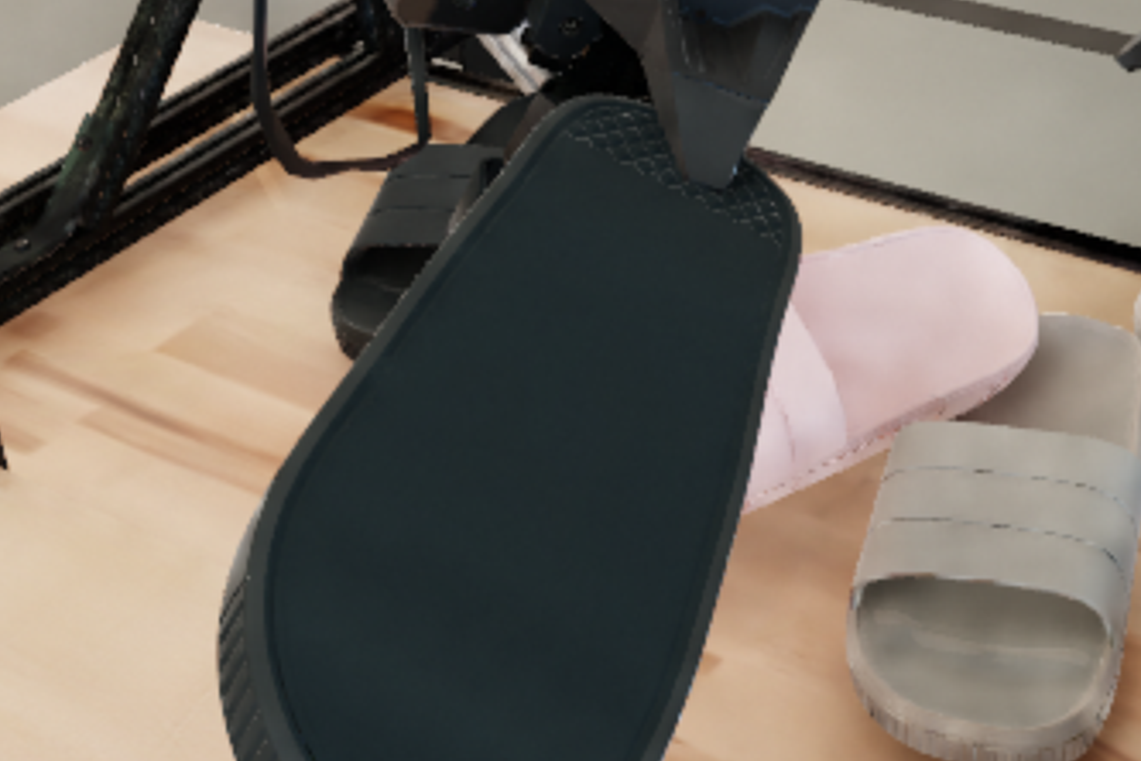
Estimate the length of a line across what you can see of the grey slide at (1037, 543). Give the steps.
True size: about 9.7 cm
Edge pixels: (870, 515), (1136, 560)
Size in the image = sqrt((1136 - 870)^2 + (560 - 515)^2) = 270 px
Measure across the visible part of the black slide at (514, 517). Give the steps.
True size: about 9.0 cm
Edge pixels: (315, 418), (712, 616)
Size in the image = sqrt((712 - 315)^2 + (616 - 418)^2) = 444 px
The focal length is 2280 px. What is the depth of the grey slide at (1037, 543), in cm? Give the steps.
Depth = focal length * true size / size in the image = 2280 * 9.7 / 270 = 81.9 cm
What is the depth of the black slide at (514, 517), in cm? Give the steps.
Depth = focal length * true size / size in the image = 2280 * 9.0 / 444 = 46.2 cm
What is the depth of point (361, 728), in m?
0.422
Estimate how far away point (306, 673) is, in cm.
42.4
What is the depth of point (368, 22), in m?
1.253
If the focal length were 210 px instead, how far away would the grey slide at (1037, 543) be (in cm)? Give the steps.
Depth = focal length * true size / size in the image = 210 * 9.7 / 270 = 7.5 cm
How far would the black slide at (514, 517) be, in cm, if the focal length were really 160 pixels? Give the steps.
Depth = focal length * true size / size in the image = 160 * 9.0 / 444 = 3.2 cm
